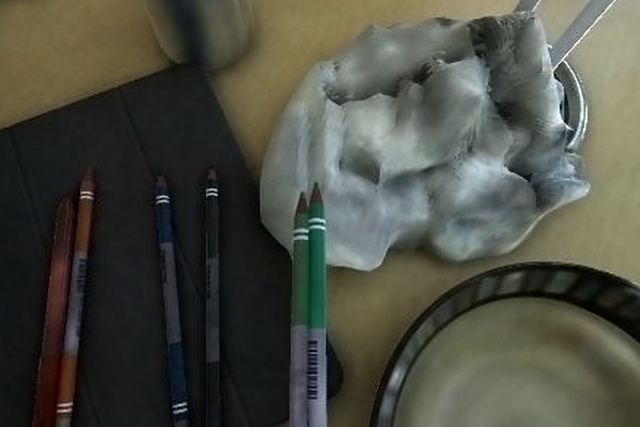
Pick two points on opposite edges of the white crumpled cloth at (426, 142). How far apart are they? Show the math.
Real size: about 17.0 cm
Edge pixels: (263, 162), (566, 125)
Apparent size = sqrt((566 - 263)^2 + (162 - 125)^2) = 305 px
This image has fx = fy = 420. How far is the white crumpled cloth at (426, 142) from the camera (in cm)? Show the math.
Distance from the camera = focal length * real size / apparent size = 420 * 17.0 / 305 = 23.4 cm
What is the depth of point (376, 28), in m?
0.272
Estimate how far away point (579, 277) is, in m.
0.228
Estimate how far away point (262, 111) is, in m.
0.316
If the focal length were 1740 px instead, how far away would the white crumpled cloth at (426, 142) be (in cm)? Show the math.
Distance from the camera = focal length * real size / apparent size = 1740 * 17.0 / 305 = 97.0 cm
